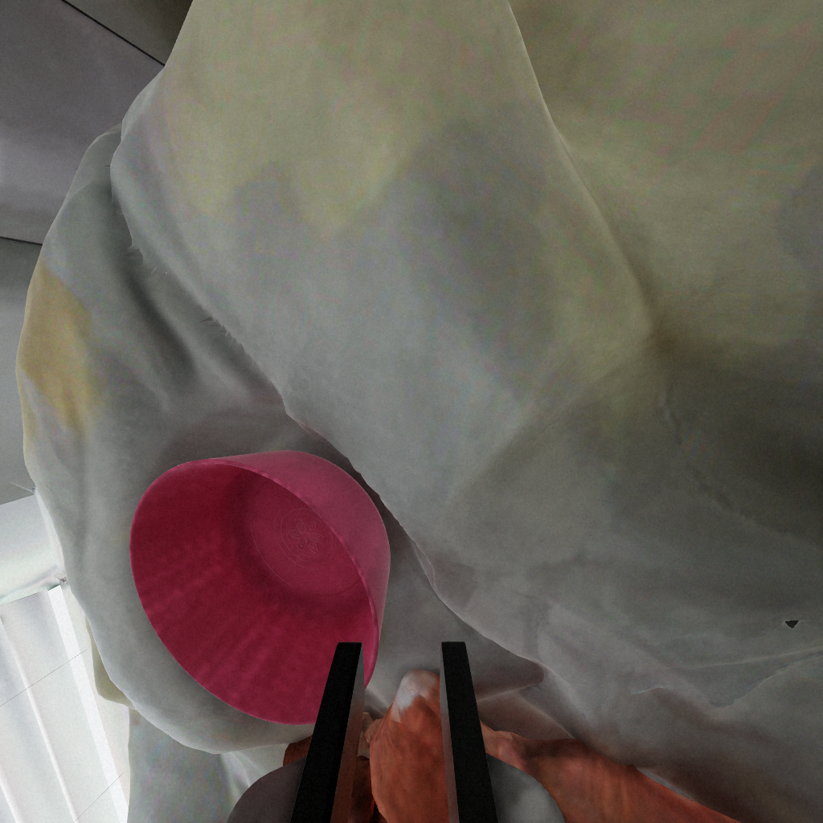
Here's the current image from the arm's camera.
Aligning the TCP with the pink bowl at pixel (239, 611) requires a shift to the left.
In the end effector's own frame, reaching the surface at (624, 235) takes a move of 5.9 cm right, 12.0 cm up and 1.6 cm forward.
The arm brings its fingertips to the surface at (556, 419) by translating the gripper 4.1 cm right, 7.2 cm up and 0.6 cm forward.
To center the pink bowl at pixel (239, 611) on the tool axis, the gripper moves 9.1 cm left and 4.8 cm down.
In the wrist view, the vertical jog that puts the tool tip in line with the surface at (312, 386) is 7.7 cm up.
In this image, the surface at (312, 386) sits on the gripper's left.
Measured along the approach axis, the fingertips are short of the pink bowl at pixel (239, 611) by 7.0 cm.
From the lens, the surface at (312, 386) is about 11.1 cm away.
